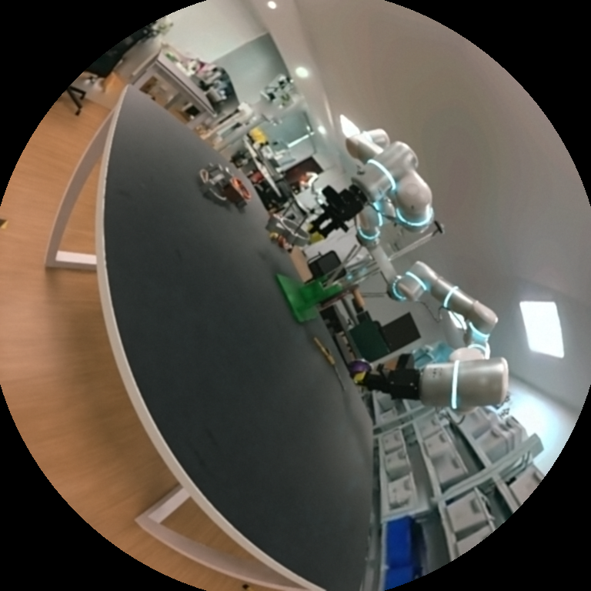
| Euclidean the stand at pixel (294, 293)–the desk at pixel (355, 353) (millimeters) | 1221 |
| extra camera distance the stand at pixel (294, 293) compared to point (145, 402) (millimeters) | 463 |
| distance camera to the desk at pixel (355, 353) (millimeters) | 1605 |
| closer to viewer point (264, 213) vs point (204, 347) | point (204, 347) |
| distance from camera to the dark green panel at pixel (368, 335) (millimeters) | 1678 |
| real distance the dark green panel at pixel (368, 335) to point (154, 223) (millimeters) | 1713 |
